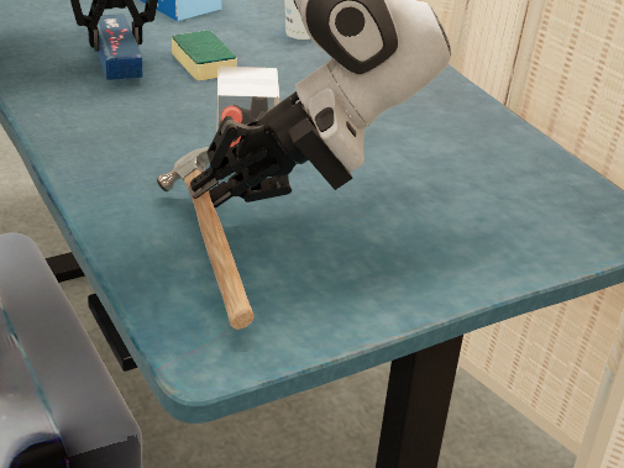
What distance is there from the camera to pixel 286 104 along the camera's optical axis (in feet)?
3.911

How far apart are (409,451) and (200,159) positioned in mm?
524

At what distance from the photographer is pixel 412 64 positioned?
1150 mm

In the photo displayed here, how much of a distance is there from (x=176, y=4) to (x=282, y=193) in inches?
24.66

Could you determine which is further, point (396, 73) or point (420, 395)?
point (420, 395)

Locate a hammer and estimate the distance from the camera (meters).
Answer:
(229, 292), 1.106 meters

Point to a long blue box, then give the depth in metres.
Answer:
(118,36), 1.589 metres

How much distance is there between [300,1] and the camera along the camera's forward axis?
1147 millimetres

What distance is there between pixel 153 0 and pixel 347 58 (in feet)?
1.792

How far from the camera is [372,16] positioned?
110.6cm

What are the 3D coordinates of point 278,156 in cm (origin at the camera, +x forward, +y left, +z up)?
(122.2, 3.9, 9.2)

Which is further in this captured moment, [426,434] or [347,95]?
[426,434]

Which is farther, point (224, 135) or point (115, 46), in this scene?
point (115, 46)

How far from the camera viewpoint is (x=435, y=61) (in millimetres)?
1156

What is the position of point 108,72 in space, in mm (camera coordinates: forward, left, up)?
(1538, 303, 241)

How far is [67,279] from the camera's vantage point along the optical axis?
2.378m

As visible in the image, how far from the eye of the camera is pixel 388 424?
1466mm

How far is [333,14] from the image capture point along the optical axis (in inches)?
43.46

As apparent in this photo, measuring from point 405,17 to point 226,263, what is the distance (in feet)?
1.095
